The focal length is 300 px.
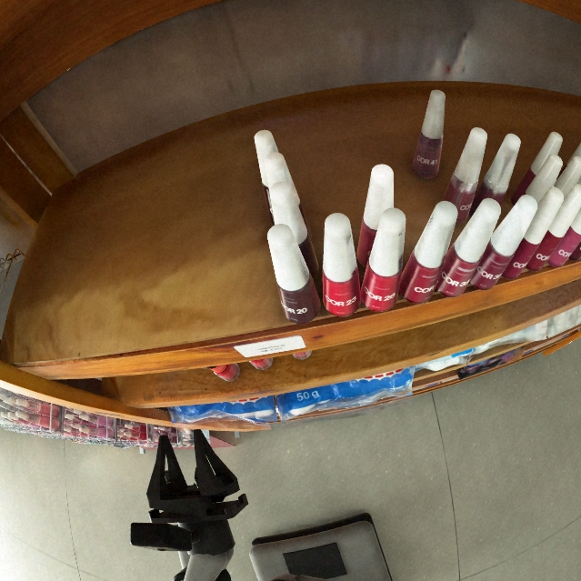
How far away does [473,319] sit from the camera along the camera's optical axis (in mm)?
387

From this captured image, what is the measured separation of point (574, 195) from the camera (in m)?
0.12

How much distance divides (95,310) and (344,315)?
225 millimetres

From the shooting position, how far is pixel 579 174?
132 mm

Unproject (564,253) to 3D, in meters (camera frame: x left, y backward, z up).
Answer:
(-0.218, -0.166, 0.028)

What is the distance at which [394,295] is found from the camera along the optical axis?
0.591ft

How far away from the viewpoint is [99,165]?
0.37m

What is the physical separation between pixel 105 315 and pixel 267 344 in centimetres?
15.3

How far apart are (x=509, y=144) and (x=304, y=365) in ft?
1.15

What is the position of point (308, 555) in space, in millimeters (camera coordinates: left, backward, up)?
(-66, -764, -940)

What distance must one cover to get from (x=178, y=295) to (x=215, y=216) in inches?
3.23

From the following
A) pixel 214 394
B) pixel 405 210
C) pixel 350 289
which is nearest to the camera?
pixel 350 289

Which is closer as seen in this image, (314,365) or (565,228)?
(565,228)

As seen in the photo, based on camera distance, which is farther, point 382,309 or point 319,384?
point 319,384

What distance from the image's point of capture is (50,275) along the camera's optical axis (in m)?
0.28

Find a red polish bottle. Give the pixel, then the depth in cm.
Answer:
(387, 271), 15.6 cm

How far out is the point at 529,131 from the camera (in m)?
0.26

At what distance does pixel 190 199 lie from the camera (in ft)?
0.93
